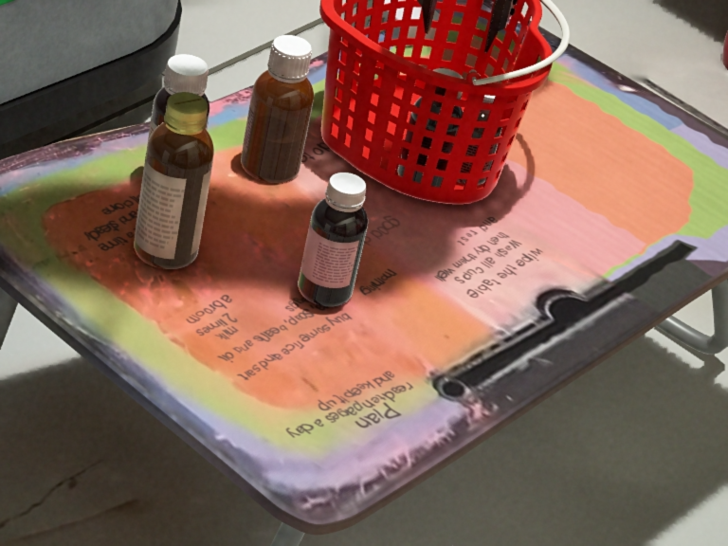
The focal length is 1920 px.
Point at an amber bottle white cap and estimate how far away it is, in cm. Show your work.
Position in the image: (268, 161)
Edge pixels: (246, 122), (307, 134)
Size in the image = √((307 − 246)² + (134 − 122)²) = 62 px
Real size ≈ 4.9 cm
Depth = focal length × real size / size in the image = 1920 × 4.9 / 62 = 151.7 cm
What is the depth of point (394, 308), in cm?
144.3
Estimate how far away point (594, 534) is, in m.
1.69
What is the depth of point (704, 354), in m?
1.92
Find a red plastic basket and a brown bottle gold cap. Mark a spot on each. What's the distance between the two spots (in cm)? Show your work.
Red plastic basket: pixel (359, 134), depth ≈ 155.4 cm
Brown bottle gold cap: pixel (169, 177), depth ≈ 137.8 cm
Gap in the image plane ≈ 14.3 cm
Depth gap = 155.4 − 137.8 = 17.6 cm
Straight-line distance = √(gap in the image plane² + depth gap²) = √(14.3² + 17.6²) = 22.7 cm
